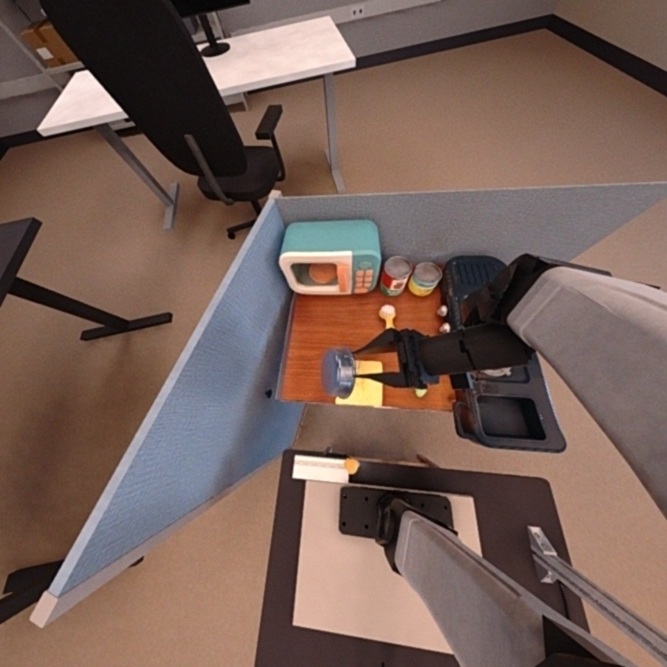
The silver pot at (333,363) has a depth from the camera of 13 inches.
From the camera's viewpoint, the closer of point (379,194) and point (283,445) is point (379,194).
Point (278,358) is farther from the camera than point (458,595) by 20 inches.
Measured from the camera, point (632,211) is 16 inches away.
A straight line from point (632,211) to the silver pot at (333,363) would be 27 inches long.
The distance between the lens and point (204,381) is 14 inches.
